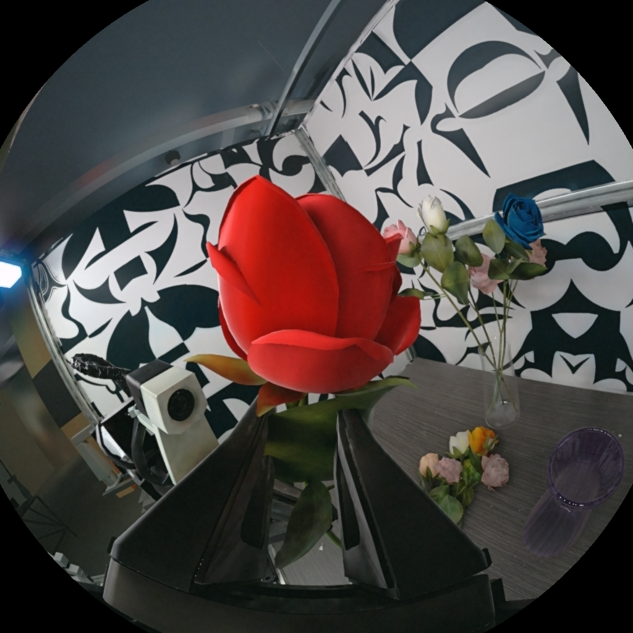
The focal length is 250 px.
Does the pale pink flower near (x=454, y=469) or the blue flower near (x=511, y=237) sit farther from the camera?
the pale pink flower
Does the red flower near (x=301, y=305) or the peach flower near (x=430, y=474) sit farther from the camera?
the peach flower
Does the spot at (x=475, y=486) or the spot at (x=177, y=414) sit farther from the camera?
the spot at (x=475, y=486)
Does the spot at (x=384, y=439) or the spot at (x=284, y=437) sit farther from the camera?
the spot at (x=384, y=439)
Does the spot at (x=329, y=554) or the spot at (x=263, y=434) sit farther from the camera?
the spot at (x=329, y=554)
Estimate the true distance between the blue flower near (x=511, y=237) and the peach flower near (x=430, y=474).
approximately 428 mm
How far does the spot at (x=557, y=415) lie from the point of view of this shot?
approximately 310 mm
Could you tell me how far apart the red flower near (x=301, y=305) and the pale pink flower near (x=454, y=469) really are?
approximately 493 mm
